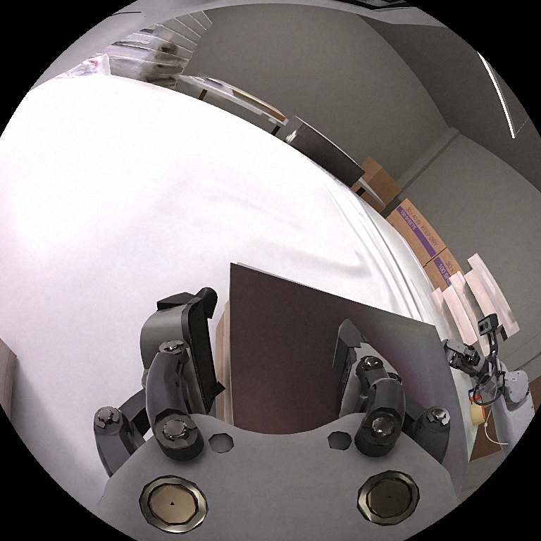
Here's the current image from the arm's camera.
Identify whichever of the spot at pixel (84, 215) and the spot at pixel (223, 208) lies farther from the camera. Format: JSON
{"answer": "spot at pixel (223, 208)"}
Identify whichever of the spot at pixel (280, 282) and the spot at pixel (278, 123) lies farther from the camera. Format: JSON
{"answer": "spot at pixel (278, 123)"}
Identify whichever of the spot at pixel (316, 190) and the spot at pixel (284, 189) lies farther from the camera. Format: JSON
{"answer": "spot at pixel (316, 190)"}
